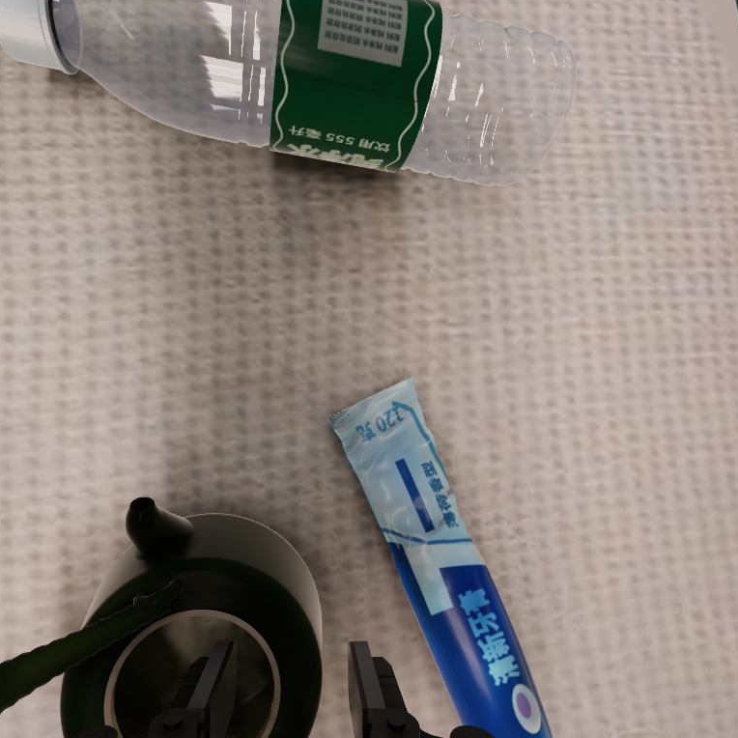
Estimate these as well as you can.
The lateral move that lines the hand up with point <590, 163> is 0.167 metres right.
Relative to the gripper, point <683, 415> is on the right.
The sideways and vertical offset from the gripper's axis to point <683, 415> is 0.218 metres right and 0.091 metres up.
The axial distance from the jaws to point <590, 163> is 0.076 metres.
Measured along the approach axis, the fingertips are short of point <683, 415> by 0.083 metres.
